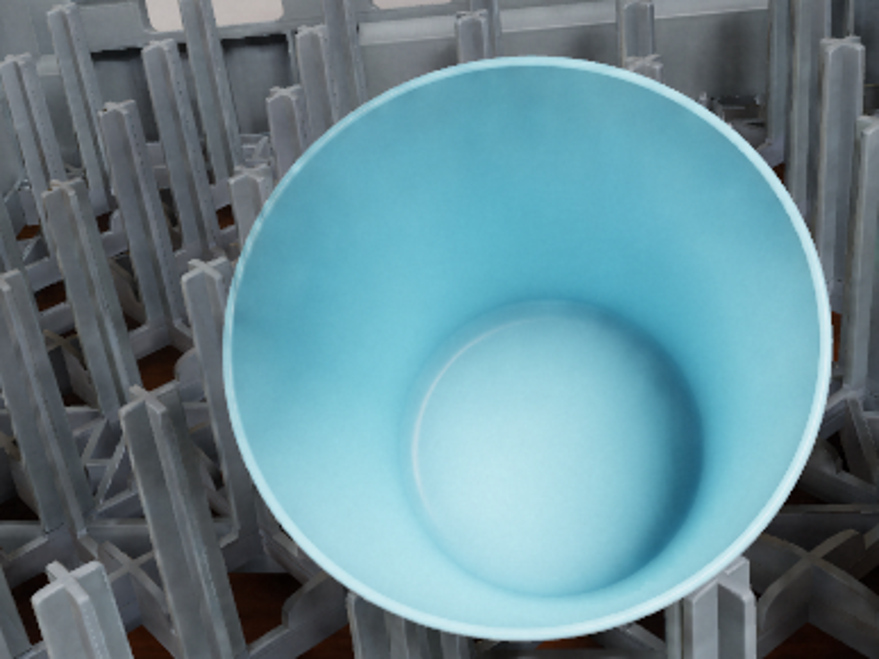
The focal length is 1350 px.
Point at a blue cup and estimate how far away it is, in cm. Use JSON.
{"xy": [403, 339], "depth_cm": 23.9}
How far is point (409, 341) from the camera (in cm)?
24.2
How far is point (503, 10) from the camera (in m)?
0.540
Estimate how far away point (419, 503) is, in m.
0.247
